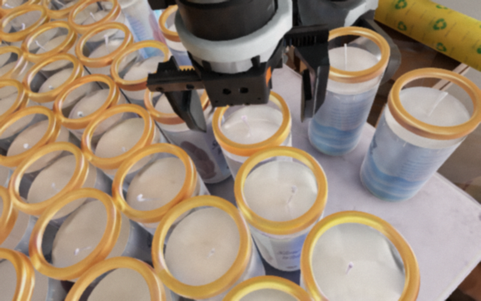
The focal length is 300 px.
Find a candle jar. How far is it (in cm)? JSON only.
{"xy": [104, 95], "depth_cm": 34.7}
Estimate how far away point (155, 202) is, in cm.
26.1
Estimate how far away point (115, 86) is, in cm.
31.4
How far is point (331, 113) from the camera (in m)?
0.32
